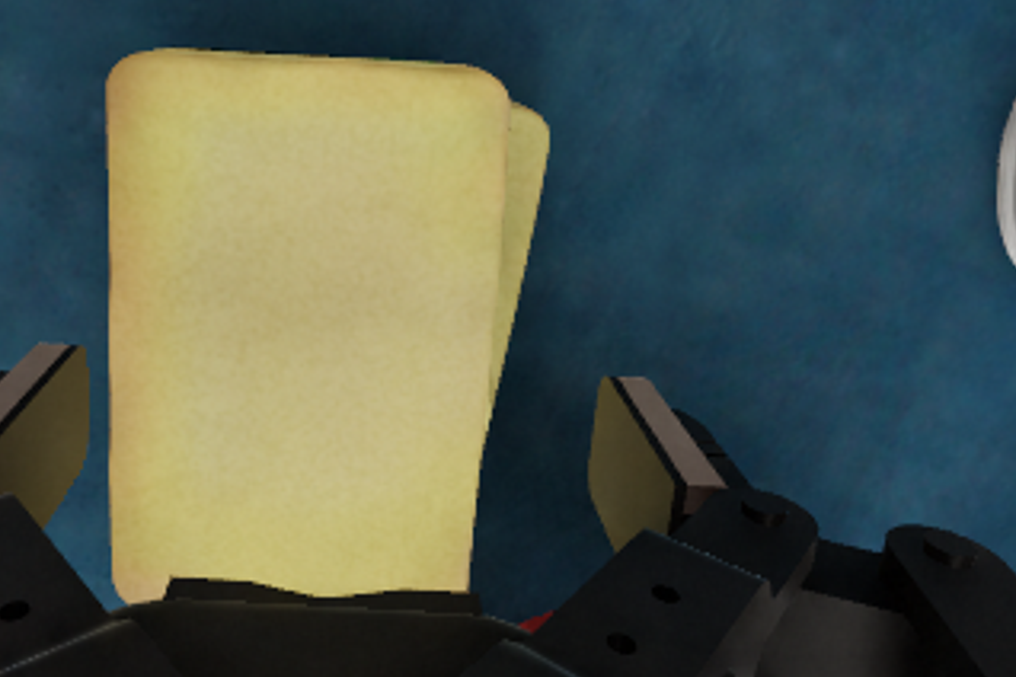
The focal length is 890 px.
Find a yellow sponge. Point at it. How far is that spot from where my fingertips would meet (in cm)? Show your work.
Where the fingertips would meet: pixel (343, 399), depth ≈ 15.5 cm
Yellow sponge: pixel (324, 403), depth ≈ 16.9 cm
Ahead = object depth - fingertip depth = 16.9 - 15.5 = 1.4 cm
Right of the fingertips ≈ -0.4 cm
Down from the fingertips ≈ 0.4 cm
Straight-line distance = √(ahead² + right² + down²) = √(1.4² + (-0.4)² + 0.4²) = 1.5 cm
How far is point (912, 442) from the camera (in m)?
0.235
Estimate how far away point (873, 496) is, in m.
0.239
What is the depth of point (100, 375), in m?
0.226
